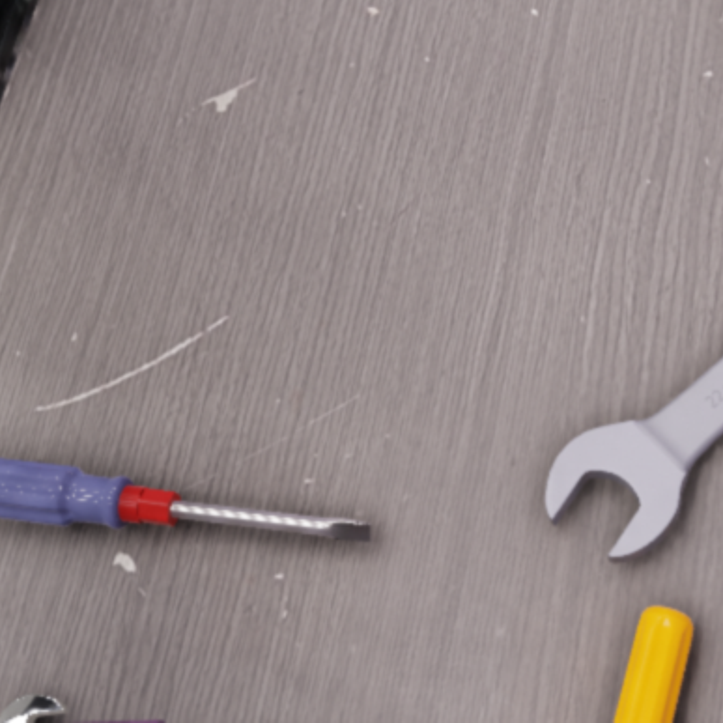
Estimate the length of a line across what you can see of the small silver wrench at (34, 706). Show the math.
Actual size ≈ 2.2 cm
Endpoints: (0, 716), (59, 700)
Size in pixels = √((59 − 0)² + (716 − 700)²) = 61 px
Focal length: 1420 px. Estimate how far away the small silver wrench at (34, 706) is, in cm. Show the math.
Depth = focal length × actual size / size in pixels = 1420 × 2.2 / 61 = 51.2 cm
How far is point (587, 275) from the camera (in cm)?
50.9
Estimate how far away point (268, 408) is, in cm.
51.7
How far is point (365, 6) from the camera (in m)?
0.58
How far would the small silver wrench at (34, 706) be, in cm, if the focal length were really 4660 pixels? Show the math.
Depth = focal length × actual size / size in pixels = 4660 × 2.2 / 61 = 168.1 cm
